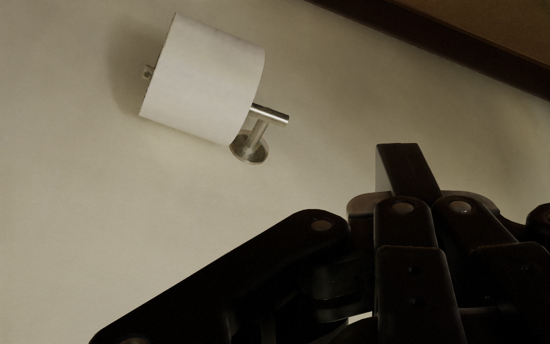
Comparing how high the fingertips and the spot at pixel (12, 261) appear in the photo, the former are higher.
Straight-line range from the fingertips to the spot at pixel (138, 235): 0.45 m.
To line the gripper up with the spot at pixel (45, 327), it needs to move 0.23 m left.
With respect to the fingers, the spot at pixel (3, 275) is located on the left.
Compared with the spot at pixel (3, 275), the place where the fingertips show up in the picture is higher.
